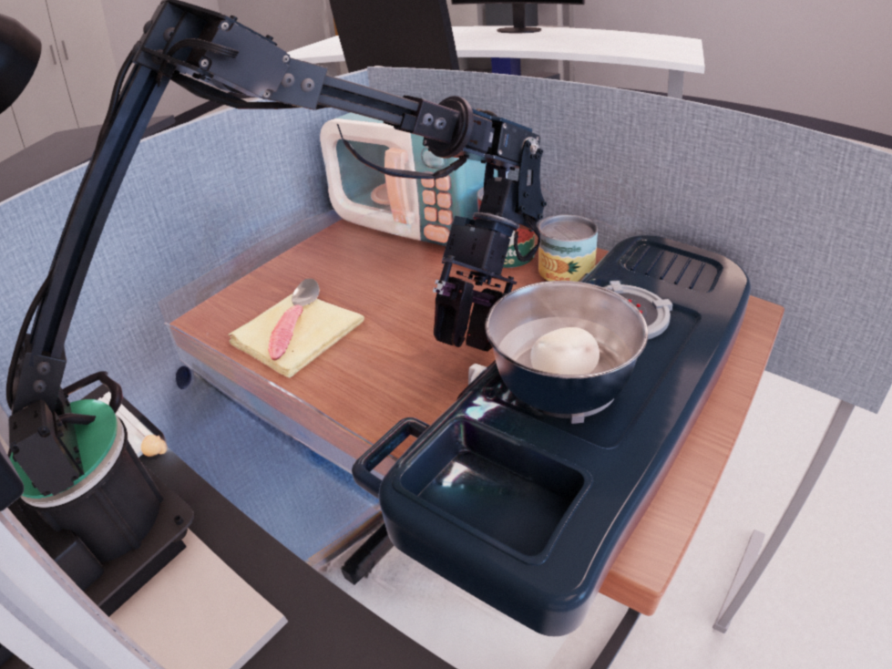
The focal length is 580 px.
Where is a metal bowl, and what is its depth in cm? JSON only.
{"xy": [551, 394], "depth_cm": 38.7}
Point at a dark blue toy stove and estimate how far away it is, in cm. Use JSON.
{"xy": [518, 536], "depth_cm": 37.5}
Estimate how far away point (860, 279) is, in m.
0.507
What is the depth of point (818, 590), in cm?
99.9
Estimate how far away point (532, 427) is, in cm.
40.9
